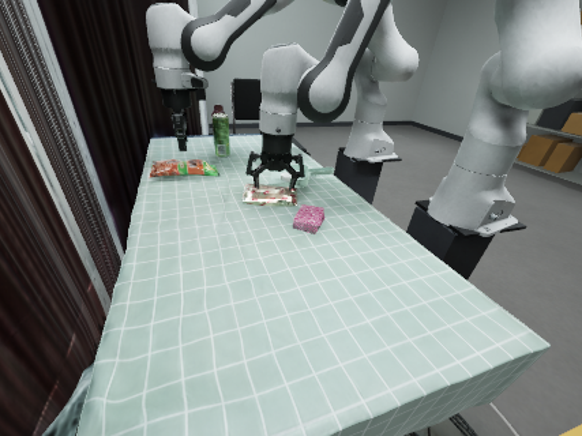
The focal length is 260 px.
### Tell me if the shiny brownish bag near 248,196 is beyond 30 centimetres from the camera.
Yes

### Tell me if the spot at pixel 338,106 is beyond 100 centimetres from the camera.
No

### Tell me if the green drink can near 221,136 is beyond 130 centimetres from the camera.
No

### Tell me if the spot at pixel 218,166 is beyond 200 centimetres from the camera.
No

